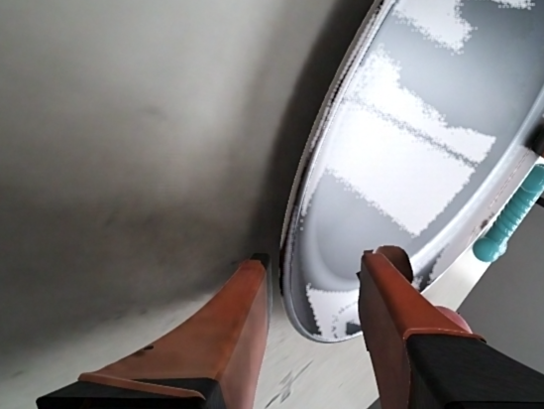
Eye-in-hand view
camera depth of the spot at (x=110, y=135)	3 inches
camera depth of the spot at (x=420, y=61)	5 inches
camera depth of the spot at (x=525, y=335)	49 inches
